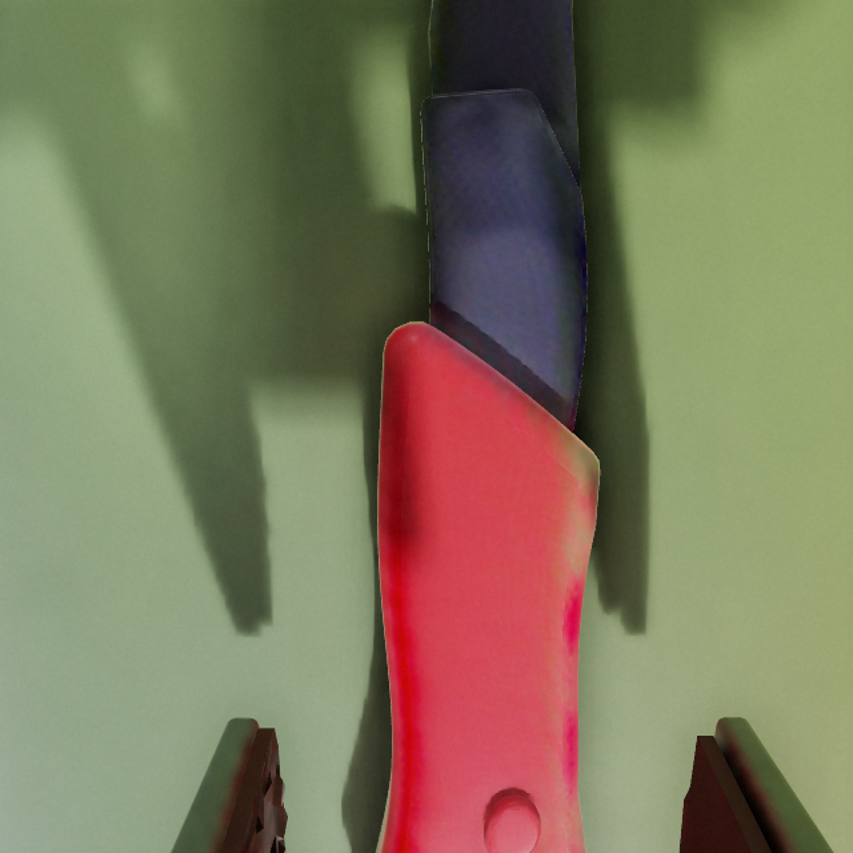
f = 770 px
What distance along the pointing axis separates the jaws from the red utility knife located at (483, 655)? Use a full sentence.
Projected onto the approach axis, the distance from the fingertips to the red utility knife comes to 0.01 metres.
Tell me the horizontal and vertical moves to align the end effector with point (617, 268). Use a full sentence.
Before approaching point (617, 268), the arm must first move 0.02 metres to the right and 0.06 metres up.
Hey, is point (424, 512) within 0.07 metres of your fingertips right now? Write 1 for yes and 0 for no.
1
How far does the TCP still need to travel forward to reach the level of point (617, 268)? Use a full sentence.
In the pointing direction, the distance still to close between the jaws and point (617, 268) is 0.04 metres.
